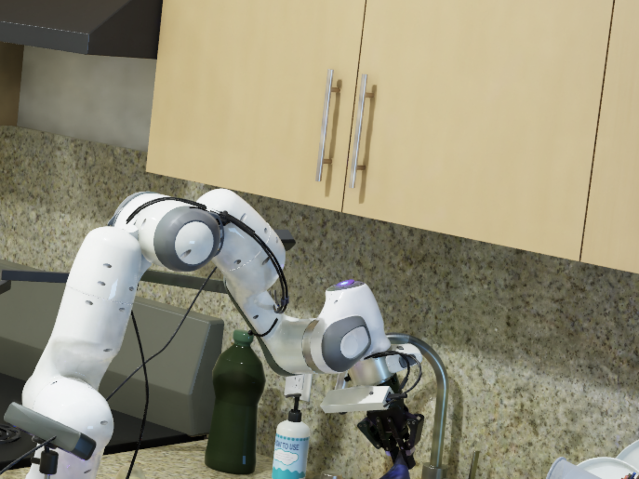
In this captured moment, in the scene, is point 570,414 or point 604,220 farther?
point 570,414

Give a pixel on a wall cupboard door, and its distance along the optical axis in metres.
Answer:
(521, 127), 3.158 metres

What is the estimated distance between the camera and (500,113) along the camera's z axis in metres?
3.18

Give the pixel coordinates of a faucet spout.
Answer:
(442, 389)

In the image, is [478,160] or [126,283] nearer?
[126,283]

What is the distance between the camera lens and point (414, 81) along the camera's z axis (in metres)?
3.30

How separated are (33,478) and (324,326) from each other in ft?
1.85

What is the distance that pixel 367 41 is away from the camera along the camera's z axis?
11.046 feet

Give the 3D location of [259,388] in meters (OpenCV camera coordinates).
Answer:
(-0.119, 0.299, 3.750)

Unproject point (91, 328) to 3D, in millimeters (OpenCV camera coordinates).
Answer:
(-355, 139, 2909)

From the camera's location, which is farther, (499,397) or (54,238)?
(54,238)

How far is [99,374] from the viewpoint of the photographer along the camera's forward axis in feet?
9.82

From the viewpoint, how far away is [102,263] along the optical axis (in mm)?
2907

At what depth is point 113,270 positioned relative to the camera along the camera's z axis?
2909 mm

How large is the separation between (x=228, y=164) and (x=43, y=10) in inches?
19.67

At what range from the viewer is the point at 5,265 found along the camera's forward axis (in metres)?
4.40

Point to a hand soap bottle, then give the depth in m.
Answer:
[285, 451], 3.703 m

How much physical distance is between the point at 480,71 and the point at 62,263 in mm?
1473

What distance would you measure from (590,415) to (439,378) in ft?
1.00

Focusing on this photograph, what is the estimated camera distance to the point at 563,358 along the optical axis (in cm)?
346.2
